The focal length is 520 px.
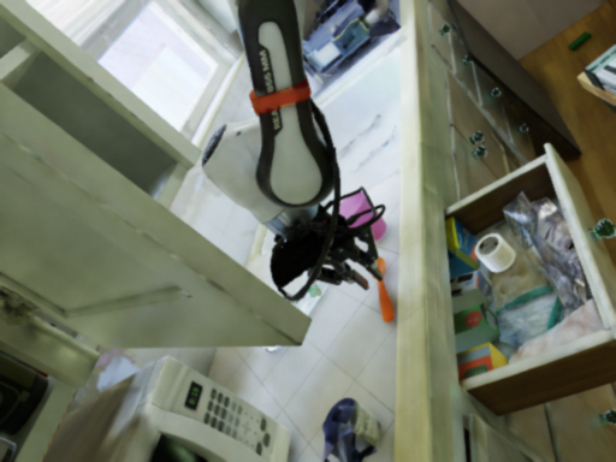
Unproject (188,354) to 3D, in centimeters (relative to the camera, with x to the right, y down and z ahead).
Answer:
(-25.8, 26.6, 112.4)

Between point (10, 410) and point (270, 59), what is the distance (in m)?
0.495

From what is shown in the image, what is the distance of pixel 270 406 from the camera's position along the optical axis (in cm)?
90.8

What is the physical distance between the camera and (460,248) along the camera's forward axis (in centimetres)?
103.4

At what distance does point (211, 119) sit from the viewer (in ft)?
5.178

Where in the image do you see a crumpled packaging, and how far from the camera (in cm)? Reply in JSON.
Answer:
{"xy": [546, 229], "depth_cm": 96.9}

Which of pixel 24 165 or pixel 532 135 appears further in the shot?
pixel 532 135

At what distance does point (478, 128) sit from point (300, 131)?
47.36 inches

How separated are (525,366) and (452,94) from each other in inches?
41.70

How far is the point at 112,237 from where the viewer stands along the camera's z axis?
0.315 metres

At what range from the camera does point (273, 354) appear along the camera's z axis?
3.300ft

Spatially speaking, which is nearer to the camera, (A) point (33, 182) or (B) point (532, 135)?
(A) point (33, 182)

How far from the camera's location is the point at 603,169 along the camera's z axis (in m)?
1.910

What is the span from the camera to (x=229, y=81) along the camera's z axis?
5.772ft

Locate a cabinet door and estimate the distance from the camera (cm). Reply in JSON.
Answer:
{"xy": [86, 272], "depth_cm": 42.3}

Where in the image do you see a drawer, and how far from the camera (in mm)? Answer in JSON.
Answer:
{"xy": [546, 368], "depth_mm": 734}

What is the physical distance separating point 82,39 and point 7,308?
3.243 ft

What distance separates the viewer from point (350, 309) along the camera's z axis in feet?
3.021

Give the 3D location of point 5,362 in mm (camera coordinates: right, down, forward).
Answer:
(-357, 155, 615)

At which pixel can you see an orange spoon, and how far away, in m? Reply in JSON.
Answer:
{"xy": [388, 315], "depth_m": 0.827}

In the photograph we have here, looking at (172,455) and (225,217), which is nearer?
(172,455)
